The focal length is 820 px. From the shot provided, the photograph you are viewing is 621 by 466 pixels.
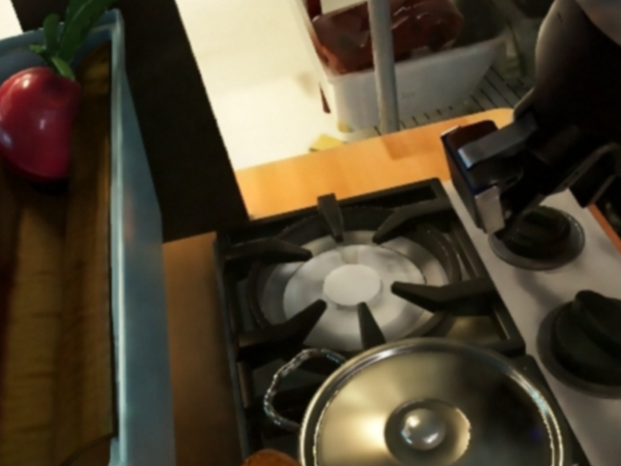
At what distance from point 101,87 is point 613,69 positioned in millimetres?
211

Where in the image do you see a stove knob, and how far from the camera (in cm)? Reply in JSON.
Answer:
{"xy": [590, 330], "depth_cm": 38.7}

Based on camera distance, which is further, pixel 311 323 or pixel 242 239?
pixel 242 239

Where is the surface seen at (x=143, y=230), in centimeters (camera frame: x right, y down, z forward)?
(-7.6, -0.1, 37.0)

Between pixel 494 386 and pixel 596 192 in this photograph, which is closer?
pixel 494 386

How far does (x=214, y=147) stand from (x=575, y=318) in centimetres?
22.0

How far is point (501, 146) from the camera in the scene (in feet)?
1.114

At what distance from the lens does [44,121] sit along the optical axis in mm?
356

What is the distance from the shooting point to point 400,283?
42.2 centimetres

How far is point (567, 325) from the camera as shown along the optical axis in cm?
39.8

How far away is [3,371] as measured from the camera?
29.4 centimetres

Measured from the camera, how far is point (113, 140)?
1.068ft

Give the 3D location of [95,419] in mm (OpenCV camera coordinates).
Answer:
(-60, 52, 226)

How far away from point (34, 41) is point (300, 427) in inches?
8.99

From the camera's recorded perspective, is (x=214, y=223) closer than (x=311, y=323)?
No

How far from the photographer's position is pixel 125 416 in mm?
219

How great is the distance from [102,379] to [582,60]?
194mm

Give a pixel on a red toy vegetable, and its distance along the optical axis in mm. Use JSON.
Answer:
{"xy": [41, 118], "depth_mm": 356}

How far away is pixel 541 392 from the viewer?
0.322 metres
